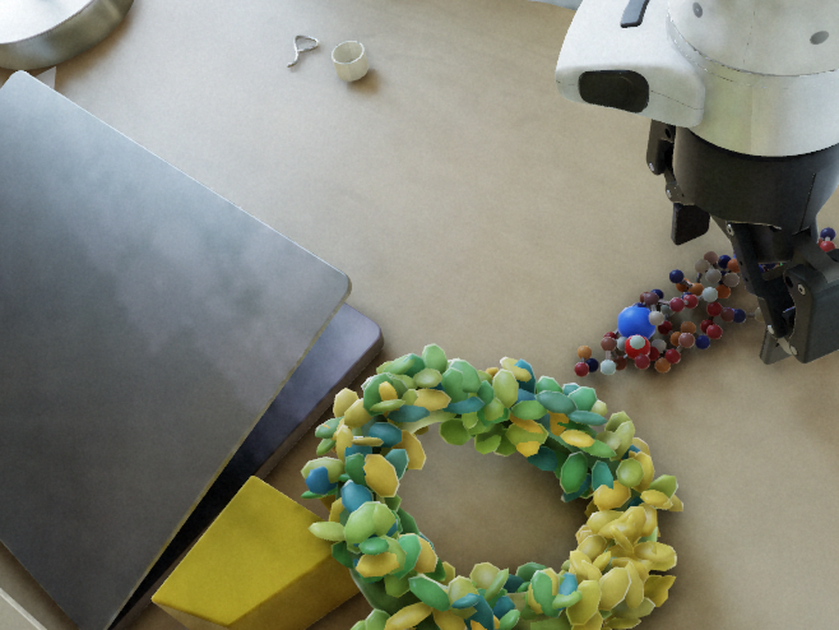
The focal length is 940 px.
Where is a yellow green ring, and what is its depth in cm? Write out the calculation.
Location: (378, 537)
Endpoints: (308, 488), (675, 553)
Span in the image = sqrt((675 - 308)**2 + (553 - 488)**2) = 373 px
Real span ~ 18.0 cm
Distance from the camera = focal length * real span / span in the image = 940 * 18.0 / 373 = 45.4 cm
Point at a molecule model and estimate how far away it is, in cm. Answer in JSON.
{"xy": [644, 322], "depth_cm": 54.1}
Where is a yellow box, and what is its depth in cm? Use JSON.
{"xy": [235, 568], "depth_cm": 47.1}
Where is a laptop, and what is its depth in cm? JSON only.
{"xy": [72, 295], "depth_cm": 60.9}
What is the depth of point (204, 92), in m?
0.768
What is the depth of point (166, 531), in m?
0.520
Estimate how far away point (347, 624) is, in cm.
50.6
